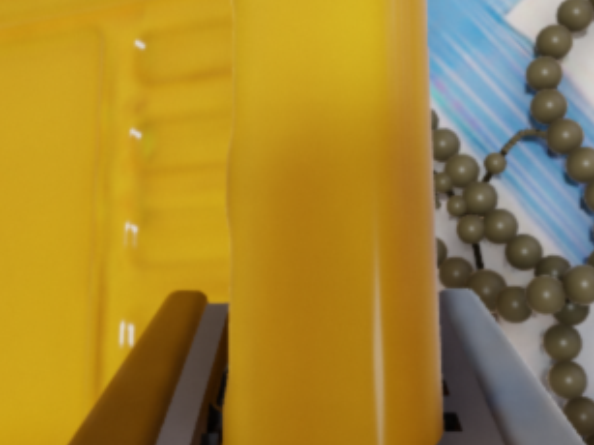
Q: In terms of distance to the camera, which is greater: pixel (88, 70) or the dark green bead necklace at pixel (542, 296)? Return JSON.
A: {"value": "dark green bead necklace at pixel (542, 296)"}
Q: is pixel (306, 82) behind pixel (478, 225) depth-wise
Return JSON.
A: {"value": false}
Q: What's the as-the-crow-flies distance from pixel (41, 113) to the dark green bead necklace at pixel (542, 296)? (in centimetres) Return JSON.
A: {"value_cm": 10.8}
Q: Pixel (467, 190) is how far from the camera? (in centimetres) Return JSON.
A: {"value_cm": 18.3}
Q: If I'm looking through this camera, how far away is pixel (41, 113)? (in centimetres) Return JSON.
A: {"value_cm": 13.2}
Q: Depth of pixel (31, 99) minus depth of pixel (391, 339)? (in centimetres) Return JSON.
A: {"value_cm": 9.2}
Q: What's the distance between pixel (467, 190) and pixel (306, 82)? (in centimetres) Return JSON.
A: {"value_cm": 14.4}
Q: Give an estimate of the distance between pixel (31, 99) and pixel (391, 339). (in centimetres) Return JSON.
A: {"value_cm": 10.8}
